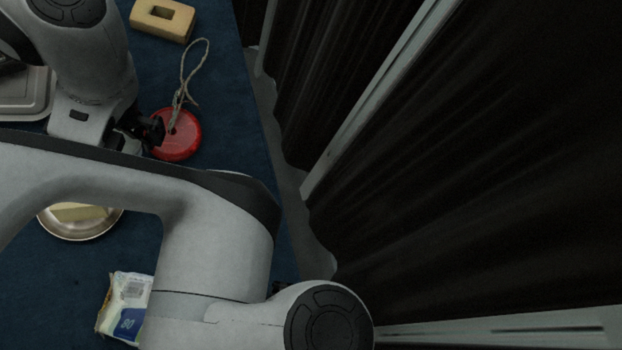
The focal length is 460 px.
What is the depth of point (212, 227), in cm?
35.8
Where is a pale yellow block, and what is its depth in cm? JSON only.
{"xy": [180, 33], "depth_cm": 82.7}
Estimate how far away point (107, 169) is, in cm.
31.1
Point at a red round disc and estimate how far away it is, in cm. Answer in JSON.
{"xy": [170, 150], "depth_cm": 76.8}
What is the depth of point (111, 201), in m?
0.330
